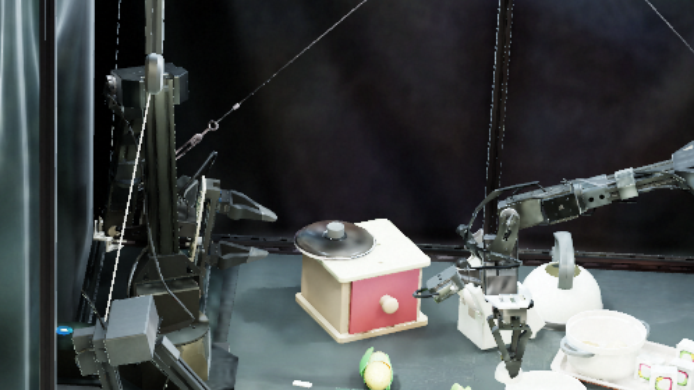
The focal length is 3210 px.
From where the picture was taken, pixel column 520, row 36 is about 480 centimeters away.
Along the camera's viewing axis, pixel column 594, row 268 is 495 centimeters out.
The estimated depth of the wooden box at pixel column 339, row 290 from the camera is 469 centimeters.
Seen from the camera, the pot lid at pixel column 318, row 238 lies at a depth of 473 centimeters.
